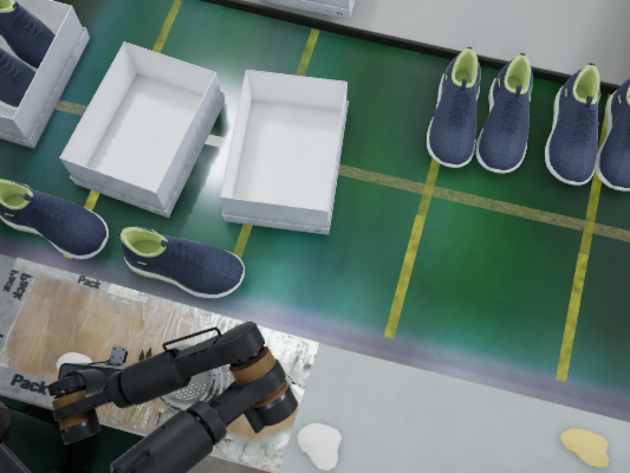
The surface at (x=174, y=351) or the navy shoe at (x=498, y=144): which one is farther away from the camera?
The navy shoe at (x=498, y=144).
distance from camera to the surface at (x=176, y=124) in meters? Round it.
About 1.7m.
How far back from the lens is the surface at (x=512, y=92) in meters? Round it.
About 1.6m.
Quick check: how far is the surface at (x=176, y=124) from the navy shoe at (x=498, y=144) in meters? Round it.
About 0.7m.
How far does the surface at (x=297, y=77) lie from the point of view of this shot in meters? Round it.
About 1.6m.
